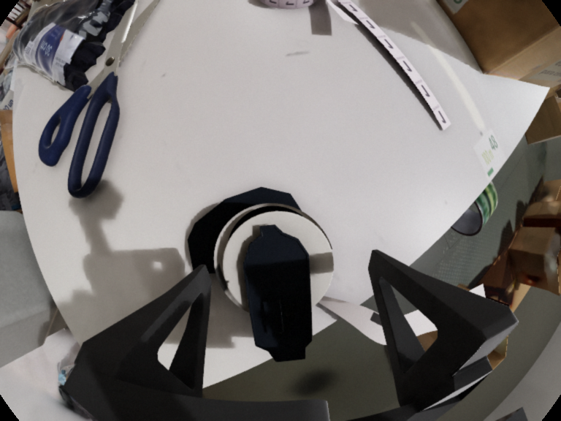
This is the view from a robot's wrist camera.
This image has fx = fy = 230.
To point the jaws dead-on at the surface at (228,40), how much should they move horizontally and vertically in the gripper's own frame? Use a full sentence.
To line the gripper up with the surface at (228,40) in its own frame, it should move 1.8 inches to the left and 5.2 inches up.

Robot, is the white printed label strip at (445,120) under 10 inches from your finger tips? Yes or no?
Yes.

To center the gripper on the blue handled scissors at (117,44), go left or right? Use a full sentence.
To line up with the blue handled scissors at (117,44), the gripper must shift left.

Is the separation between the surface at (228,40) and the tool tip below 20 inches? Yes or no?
Yes.

